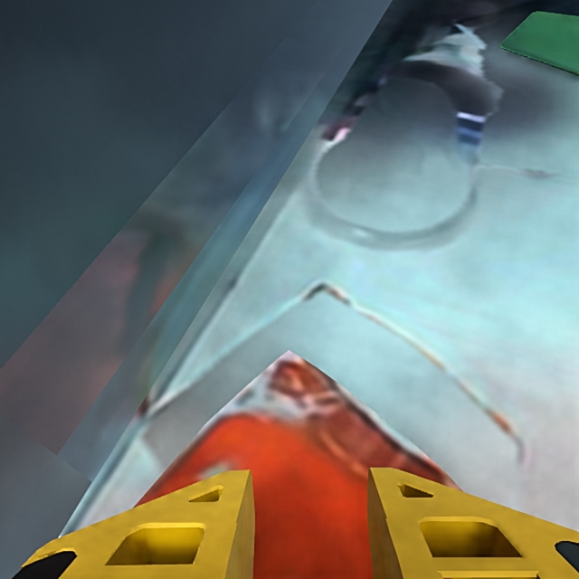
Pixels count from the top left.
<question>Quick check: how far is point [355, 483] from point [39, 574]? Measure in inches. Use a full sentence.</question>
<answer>Point [39, 574] lies at a distance from point [355, 483] of about 3.0 inches.</answer>
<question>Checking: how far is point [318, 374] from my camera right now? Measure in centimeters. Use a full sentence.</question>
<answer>Point [318, 374] appears at a camera distance of 13.4 centimeters.</answer>
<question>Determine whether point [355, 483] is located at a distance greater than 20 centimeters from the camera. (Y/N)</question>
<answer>N</answer>
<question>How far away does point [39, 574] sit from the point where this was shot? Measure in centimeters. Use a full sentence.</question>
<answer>Measured from the camera, point [39, 574] is 5.5 centimeters away.</answer>
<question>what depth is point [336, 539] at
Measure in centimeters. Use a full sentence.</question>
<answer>From the viewpoint of this photo, point [336, 539] is 10.9 centimeters away.</answer>
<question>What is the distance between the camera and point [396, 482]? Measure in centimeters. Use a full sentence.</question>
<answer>Point [396, 482] appears at a camera distance of 7.8 centimeters.</answer>
